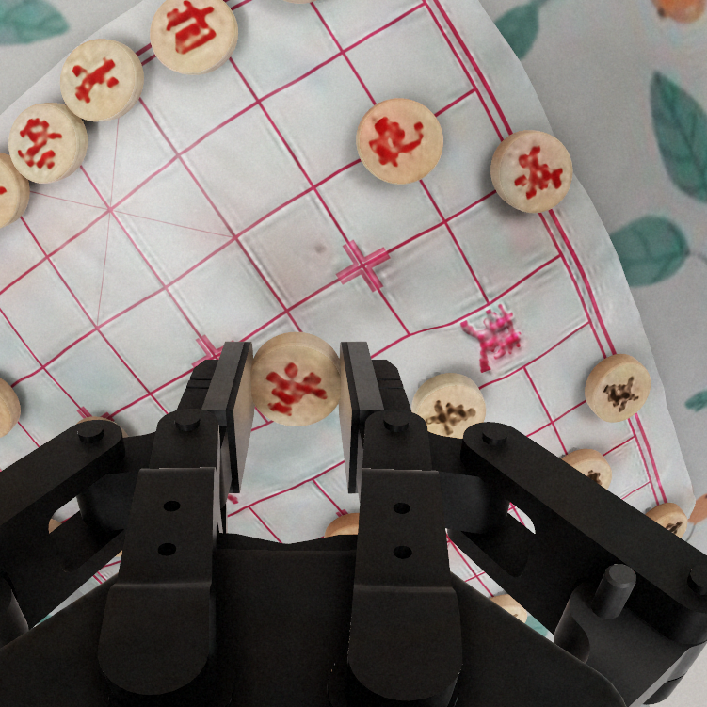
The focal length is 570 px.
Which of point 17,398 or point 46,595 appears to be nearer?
point 46,595

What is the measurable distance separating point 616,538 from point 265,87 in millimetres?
144

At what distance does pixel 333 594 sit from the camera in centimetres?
7.3

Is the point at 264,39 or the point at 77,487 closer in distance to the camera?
the point at 77,487

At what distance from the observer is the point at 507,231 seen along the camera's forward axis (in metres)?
0.17

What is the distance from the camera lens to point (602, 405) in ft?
0.63

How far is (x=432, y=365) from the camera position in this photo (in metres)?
0.19

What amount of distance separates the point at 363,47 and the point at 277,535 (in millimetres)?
180

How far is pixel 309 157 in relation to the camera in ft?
0.53

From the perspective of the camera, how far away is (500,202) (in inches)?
6.73

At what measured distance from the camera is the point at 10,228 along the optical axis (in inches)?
6.45

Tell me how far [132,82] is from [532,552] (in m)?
0.15

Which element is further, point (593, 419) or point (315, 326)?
point (593, 419)

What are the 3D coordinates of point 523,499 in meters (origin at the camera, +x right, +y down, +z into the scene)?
(0.029, 0.025, 0.093)

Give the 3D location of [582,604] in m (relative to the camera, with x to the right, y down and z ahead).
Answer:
(0.035, 0.039, 0.077)

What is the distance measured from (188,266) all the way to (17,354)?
7.5 cm

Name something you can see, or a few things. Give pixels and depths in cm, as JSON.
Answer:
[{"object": "wooden chess disc", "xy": [629, 387], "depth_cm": 19.1}, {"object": "wooden chess piece red cannon", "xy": [405, 154], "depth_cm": 15.3}, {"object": "wooden xiangqi disc", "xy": [105, 80], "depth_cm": 13.8}, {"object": "red elephant chess disc", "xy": [201, 43], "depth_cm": 13.6}]

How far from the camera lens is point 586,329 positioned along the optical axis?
191 millimetres
